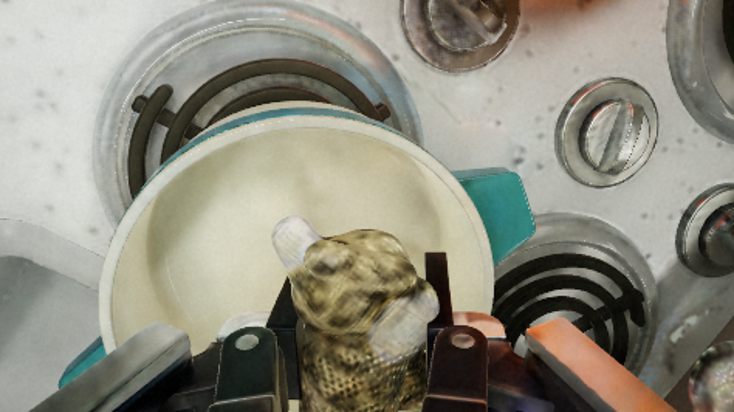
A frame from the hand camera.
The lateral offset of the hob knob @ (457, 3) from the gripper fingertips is 2.9 cm to the right.
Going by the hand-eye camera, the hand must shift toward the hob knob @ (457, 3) up.
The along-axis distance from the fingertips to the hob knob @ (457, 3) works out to 9.2 cm.
